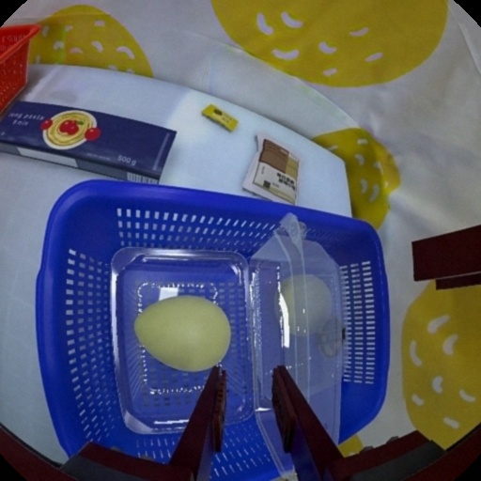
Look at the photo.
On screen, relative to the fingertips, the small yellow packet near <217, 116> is higher.
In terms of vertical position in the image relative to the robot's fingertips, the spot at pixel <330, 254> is further up.
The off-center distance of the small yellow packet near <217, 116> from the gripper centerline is 4.1 cm to the left.
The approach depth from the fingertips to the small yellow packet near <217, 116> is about 18.0 cm.
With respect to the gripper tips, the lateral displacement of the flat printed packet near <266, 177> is 3.4 cm to the right.
